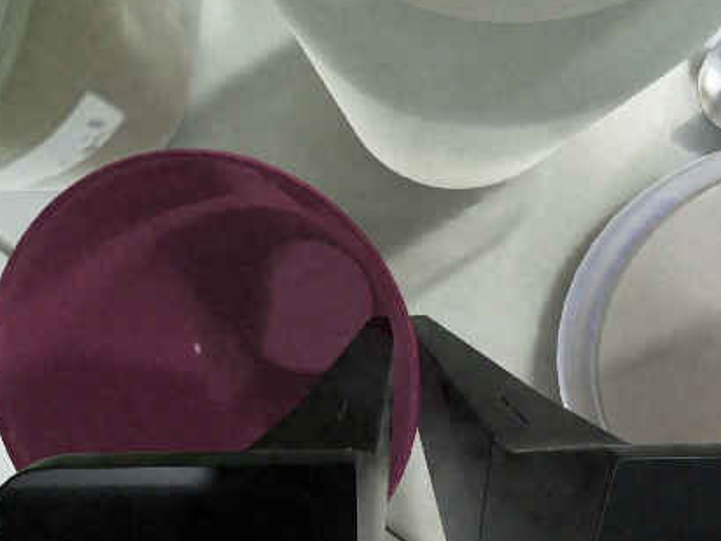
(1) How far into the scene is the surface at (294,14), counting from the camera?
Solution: 88 mm
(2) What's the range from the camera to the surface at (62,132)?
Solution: 151 mm
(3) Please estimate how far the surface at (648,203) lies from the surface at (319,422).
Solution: 165 mm
